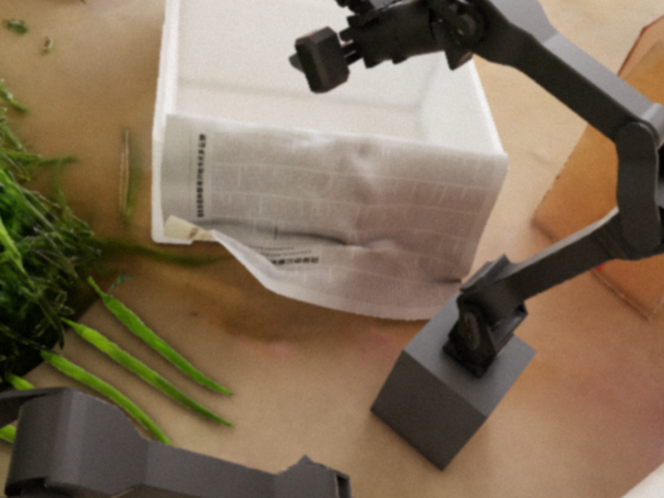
The distance from the camera to the green chilli at (120, 307) is 1.089 metres.
The distance separating the green chilli at (120, 307) and the white newspaper sheet at (364, 221) is roughly 0.395 metres.
The camera depth at point (423, 267) is 1.219 metres.
The distance between the lens and the white newspaper sheet at (364, 221) is 1.086 metres.
From point (423, 267) to point (48, 258) it is 0.600 metres.
